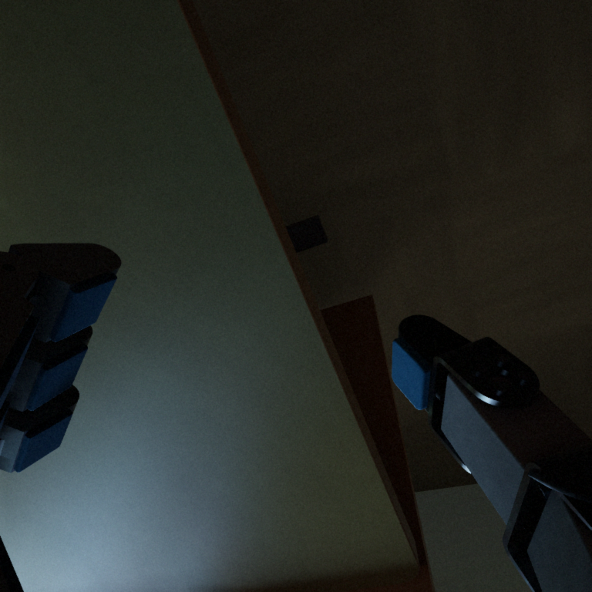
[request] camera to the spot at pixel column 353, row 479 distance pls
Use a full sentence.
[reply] Measured from the camera, the spot at pixel column 353, row 479 is 427 mm away.
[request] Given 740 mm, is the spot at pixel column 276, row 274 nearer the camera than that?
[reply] yes
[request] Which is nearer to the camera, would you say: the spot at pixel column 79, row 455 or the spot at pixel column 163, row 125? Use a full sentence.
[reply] Of the spot at pixel column 79, row 455 and the spot at pixel column 163, row 125, the camera is closer to the spot at pixel column 163, row 125.
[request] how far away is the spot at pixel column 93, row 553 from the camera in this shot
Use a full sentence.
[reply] The range from the camera to the spot at pixel column 93, row 553 is 531 mm.
